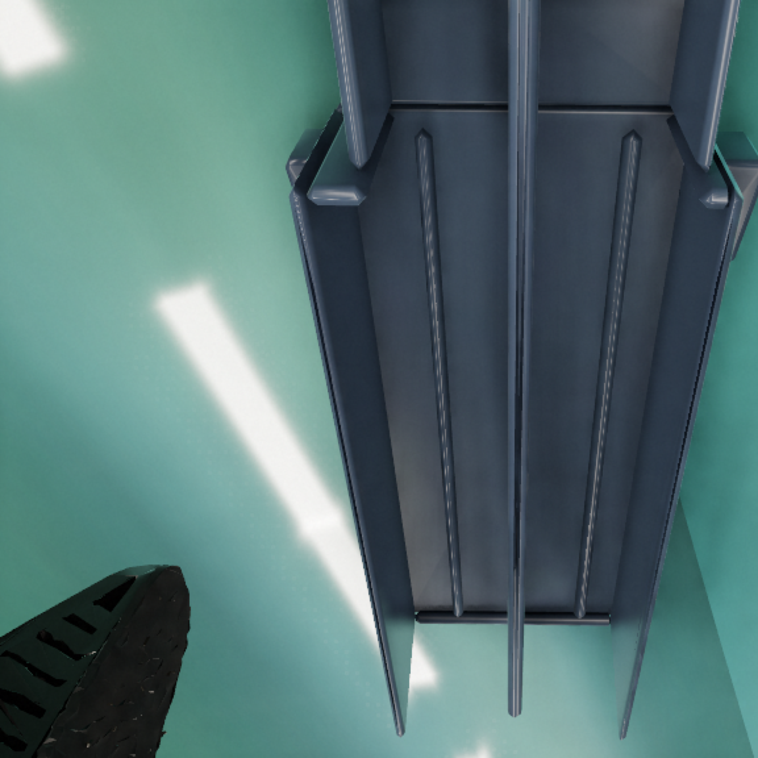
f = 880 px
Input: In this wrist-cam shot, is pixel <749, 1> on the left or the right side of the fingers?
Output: Right
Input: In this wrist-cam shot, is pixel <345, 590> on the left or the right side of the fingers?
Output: Left
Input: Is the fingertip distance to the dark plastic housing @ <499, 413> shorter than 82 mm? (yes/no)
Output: Yes
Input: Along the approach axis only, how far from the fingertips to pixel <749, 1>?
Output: 1.4 in
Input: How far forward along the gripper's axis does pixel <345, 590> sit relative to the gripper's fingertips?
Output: 1.5 in
